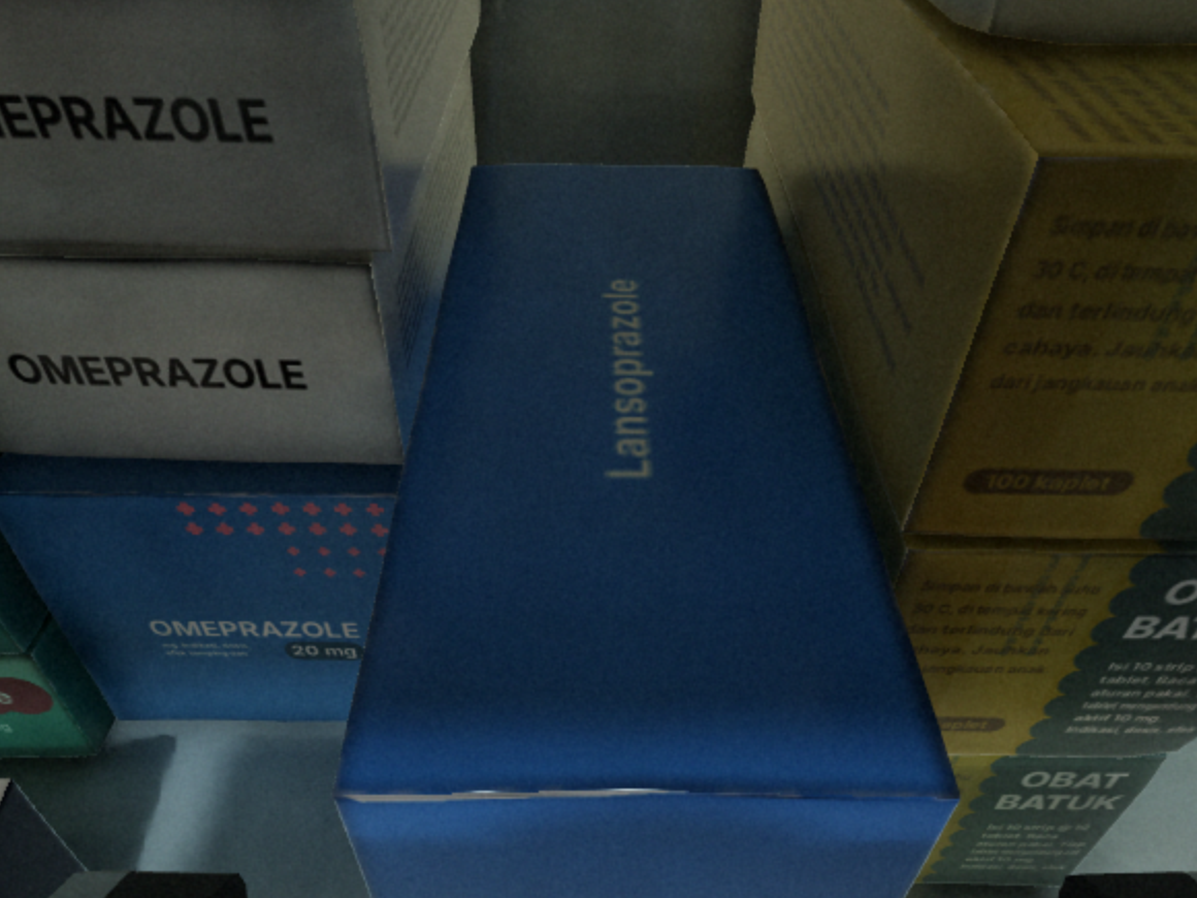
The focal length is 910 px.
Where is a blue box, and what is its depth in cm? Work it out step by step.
Position in the image: (572, 595)
Opposite edges: (382, 570), (889, 577)
Size in pixels = √((889 − 382)² + (577 − 570)²) = 507 px
Real size ≈ 7.5 cm
Distance from the camera = focal length × real size / size in pixels = 910 × 7.5 / 507 = 13.5 cm
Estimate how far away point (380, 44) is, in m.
0.156
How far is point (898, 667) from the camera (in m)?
0.122
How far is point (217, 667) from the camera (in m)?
0.239
